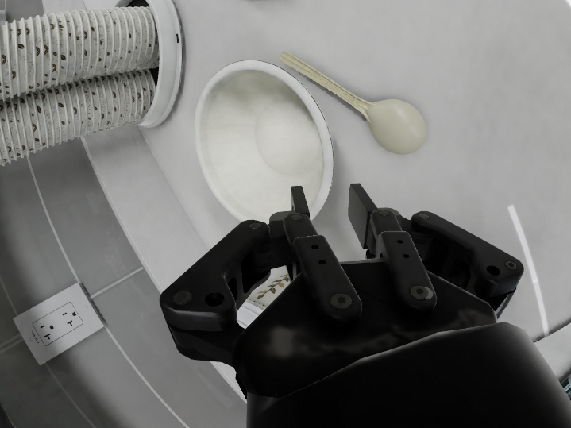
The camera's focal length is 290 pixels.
Is the white bowl @ <251, 102> leftwards compared to the claw?
A. Yes
B. No
A
Is the cream plastic spoon @ <387, 122> within a radius of 8 inches around the gripper fingertips?
A. Yes
B. No
A
Is point <214, 199> higher or lower than the gripper's aim point in the wrist camera, and by what distance?
A. down 3.8 inches
B. up 3.8 inches
A
How much does the wrist need to advance for the fingertips to be even with the white bowl @ <251, 102>?
A. 3.4 inches
B. 5.6 inches
B
